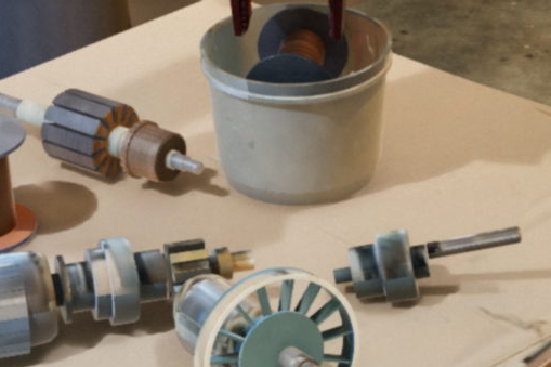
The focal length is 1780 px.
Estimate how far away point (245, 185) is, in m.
1.052
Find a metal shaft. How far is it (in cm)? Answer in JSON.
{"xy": [372, 276], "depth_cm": 94.4}
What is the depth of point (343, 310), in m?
0.853
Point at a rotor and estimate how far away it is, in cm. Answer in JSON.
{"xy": [266, 349], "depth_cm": 83.6}
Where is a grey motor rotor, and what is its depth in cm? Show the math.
Pixel: (97, 149)
Edges: (74, 166), (98, 95)
Size in pixels = sqrt((98 - 74)**2 + (166 - 95)**2) = 75 px
Real size ~ 4.6 cm
Distance = focal length * real size / size in pixels = 1780 * 4.6 / 75 = 109.2 cm
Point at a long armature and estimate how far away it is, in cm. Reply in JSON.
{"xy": [13, 310], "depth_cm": 90.4}
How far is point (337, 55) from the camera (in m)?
1.074
